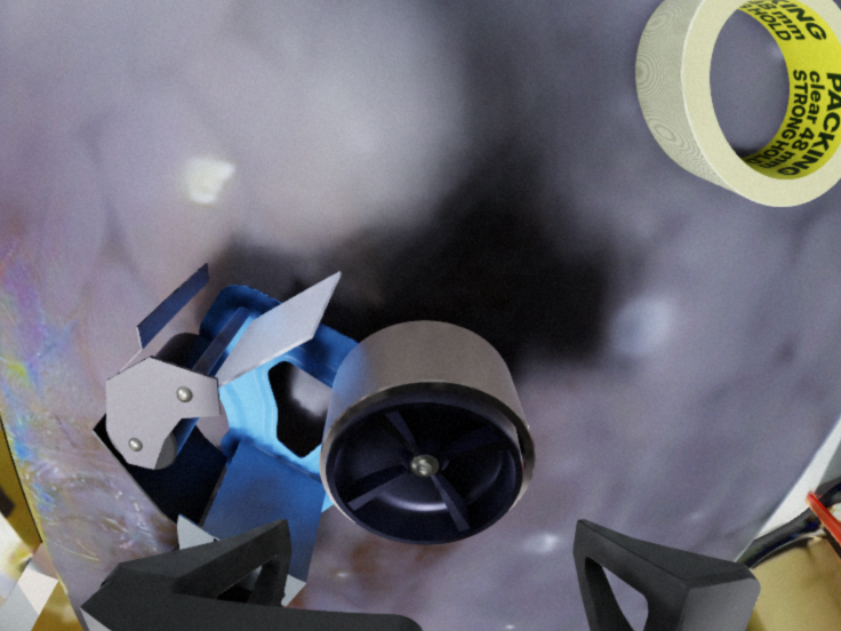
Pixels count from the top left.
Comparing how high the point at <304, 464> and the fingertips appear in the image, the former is higher.
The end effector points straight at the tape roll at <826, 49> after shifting 17.0cm to the right and 19.2cm up.
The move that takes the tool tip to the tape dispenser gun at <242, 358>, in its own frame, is 6.5cm to the left, 5.9cm up and 1.8cm forward.
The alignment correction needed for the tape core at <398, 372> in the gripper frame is 1.2cm to the left and 5.1cm up.
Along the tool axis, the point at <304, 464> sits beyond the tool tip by 8.9cm.
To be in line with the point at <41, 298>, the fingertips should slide 23.4cm to the left.
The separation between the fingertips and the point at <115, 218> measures 21.8cm.
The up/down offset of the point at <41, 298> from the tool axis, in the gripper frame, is 7.3cm up.
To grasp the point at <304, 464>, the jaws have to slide left.
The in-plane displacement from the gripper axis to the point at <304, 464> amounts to 6.7cm to the left and 1.6cm down.
